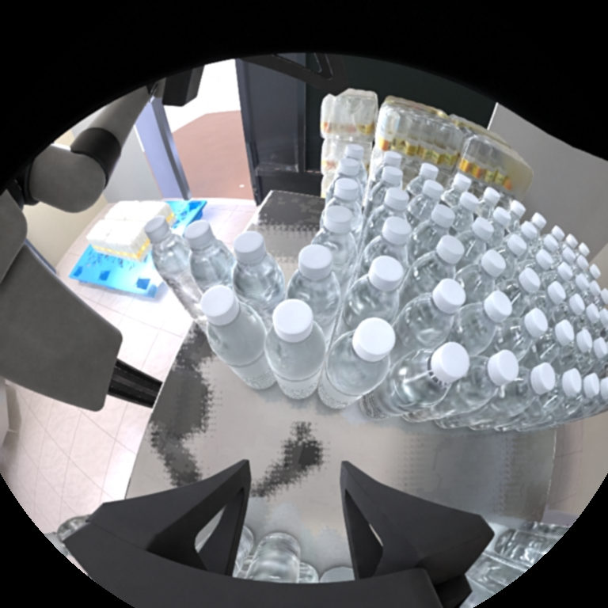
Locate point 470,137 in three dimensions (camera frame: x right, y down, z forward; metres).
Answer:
(0.664, -0.664, 0.626)

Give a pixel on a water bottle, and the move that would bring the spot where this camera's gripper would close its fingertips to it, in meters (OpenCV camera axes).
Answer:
(348,380), offset (0.040, -0.018, 0.090)

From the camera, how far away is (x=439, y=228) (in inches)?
9.64

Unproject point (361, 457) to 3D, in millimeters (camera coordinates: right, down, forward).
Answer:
(82, 219, 286)

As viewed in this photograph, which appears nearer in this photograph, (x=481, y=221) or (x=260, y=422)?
(x=481, y=221)

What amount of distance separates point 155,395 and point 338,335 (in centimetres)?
65.8

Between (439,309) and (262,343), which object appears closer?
(439,309)

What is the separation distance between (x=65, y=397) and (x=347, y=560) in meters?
0.482

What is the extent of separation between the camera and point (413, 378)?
174mm

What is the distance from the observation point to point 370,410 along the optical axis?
0.911ft

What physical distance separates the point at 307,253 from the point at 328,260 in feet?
0.060

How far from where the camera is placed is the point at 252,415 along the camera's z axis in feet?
1.045

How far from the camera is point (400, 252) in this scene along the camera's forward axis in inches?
9.18

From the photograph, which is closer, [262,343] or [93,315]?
[262,343]

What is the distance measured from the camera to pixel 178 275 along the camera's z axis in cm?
26.3

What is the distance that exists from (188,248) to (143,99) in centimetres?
32.0

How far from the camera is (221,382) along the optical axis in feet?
1.123

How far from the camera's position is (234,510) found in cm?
7.0
